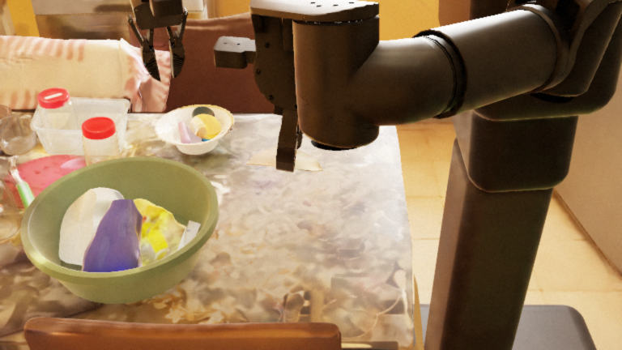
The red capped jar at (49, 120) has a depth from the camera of 1.27 m.
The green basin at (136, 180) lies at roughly 1.15 m from the camera.
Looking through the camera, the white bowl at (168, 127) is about 1.33 m away.
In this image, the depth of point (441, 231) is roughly 1.29 m.
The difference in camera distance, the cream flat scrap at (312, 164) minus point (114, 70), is -0.42 m.
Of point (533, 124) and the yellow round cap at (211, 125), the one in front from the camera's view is point (533, 124).
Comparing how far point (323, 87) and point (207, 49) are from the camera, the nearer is point (323, 87).
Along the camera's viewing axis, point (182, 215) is 1.14 m out.
